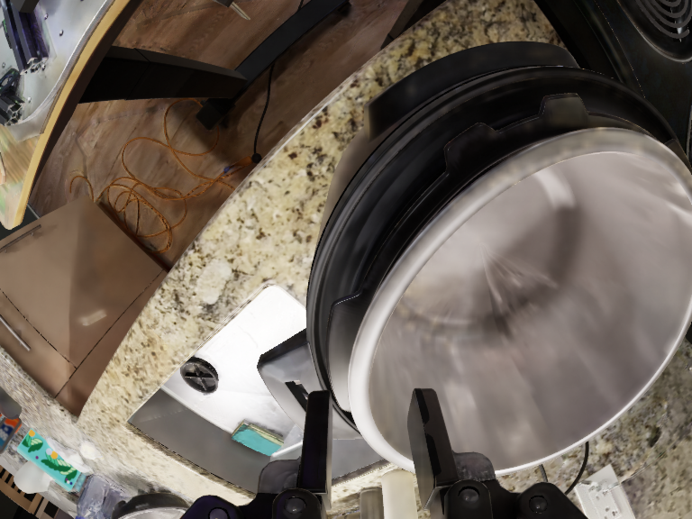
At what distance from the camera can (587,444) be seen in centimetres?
34.1

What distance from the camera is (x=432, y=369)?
0.23 meters

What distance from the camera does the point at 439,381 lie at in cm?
22.1

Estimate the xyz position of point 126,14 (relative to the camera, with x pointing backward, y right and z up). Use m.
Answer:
(-0.230, -0.242, 0.270)

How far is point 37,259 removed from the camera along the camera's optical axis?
0.70m

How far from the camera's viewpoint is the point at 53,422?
21.33 inches

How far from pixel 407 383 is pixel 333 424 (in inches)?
2.41

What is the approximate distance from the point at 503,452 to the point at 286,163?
0.941 ft

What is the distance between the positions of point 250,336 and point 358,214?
0.51m

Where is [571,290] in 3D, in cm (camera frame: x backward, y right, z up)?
(-22.4, 18.6, -2.6)

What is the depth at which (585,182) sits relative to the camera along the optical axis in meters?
0.18

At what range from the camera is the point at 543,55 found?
3.96 inches

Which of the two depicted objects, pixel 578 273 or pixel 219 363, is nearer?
pixel 578 273

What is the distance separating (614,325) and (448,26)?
0.905 ft

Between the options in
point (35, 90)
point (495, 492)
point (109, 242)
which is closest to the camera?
point (495, 492)

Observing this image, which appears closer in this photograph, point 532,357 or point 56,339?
point 532,357

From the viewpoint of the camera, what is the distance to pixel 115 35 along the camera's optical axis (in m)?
0.24
